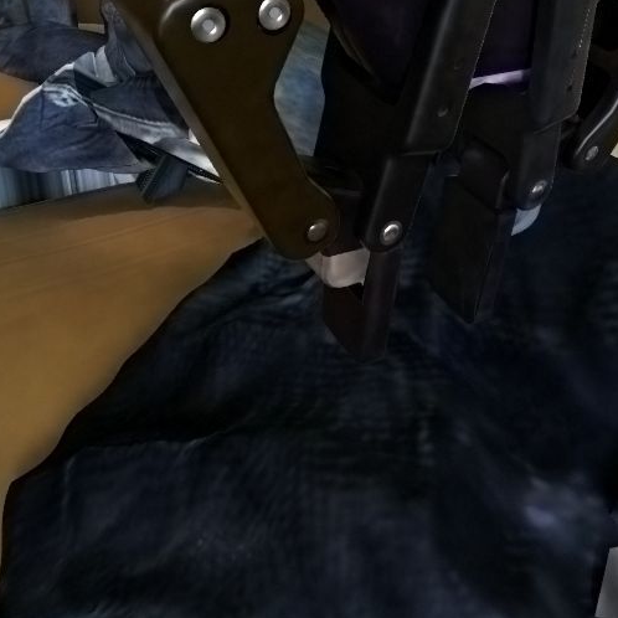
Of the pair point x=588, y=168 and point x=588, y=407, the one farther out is point x=588, y=407.
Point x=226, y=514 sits 216 millimeters from the camera.
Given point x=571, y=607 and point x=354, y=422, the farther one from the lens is point x=354, y=422.
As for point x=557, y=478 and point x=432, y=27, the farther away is point x=557, y=478.
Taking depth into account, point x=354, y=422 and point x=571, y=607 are 80 millimeters apart.
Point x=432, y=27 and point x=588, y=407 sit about 140 millimeters from each other.
